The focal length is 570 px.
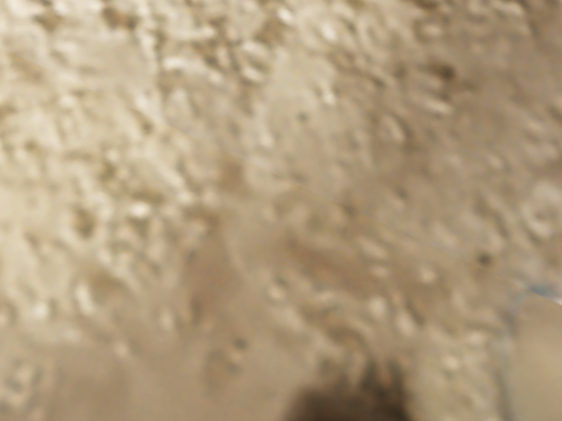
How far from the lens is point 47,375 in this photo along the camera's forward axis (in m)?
0.130

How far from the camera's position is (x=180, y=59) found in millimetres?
154

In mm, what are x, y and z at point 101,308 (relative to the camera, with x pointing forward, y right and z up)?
(134, -42, -23)

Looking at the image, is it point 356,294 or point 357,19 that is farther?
point 357,19

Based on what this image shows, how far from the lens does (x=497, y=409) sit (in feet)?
0.416

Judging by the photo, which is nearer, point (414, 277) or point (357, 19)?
point (414, 277)

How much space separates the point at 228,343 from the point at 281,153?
4.9cm

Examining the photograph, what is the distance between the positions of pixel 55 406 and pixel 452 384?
0.089 meters

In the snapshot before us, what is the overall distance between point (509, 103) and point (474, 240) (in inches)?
1.54

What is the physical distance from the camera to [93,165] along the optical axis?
145mm

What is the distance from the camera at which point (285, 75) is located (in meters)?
0.153

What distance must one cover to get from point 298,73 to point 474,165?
0.052 metres

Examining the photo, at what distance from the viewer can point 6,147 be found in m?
0.146

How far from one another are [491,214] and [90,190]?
100 mm

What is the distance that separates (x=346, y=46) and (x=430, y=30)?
2.4cm

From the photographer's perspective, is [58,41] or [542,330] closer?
[542,330]

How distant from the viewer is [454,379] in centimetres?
12.9

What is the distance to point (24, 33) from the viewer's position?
0.512 ft

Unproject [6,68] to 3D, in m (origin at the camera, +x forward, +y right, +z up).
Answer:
(0.153, -0.073, 0.038)

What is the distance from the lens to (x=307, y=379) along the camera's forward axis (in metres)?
0.129

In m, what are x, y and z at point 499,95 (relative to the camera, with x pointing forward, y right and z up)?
(0.150, 0.058, 0.030)
